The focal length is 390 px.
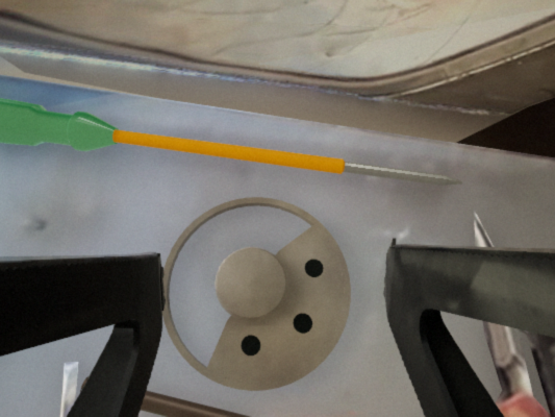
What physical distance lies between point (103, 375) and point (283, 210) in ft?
0.454

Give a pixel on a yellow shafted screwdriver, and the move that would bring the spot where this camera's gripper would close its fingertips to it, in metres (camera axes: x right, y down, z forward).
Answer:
[97,135], offset (-0.090, -0.052, 0.105)

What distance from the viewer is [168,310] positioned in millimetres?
174

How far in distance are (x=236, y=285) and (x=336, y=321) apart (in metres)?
0.048

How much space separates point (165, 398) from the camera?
16.1 centimetres

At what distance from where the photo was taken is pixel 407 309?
2.87 inches

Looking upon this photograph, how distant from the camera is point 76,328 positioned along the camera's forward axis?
4.4cm

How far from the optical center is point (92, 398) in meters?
0.060

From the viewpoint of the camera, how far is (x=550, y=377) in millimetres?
164

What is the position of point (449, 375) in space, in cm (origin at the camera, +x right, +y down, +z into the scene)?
(2.8, 2.8, 6.5)

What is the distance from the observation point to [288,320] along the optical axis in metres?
0.175

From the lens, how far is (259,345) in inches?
6.72

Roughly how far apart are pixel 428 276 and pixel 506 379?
0.139 metres

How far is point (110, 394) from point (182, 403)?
112 millimetres

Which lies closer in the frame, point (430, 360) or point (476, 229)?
point (430, 360)

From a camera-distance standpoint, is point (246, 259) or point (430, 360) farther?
point (246, 259)

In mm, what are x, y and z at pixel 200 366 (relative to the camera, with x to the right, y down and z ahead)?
(-34, 69, 167)

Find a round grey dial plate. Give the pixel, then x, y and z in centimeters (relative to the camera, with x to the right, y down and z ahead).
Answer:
(304, 280), at (1.2, 3.4, 18.0)

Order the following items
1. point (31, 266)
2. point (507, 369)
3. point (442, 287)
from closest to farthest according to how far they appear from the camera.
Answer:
point (31, 266) → point (442, 287) → point (507, 369)
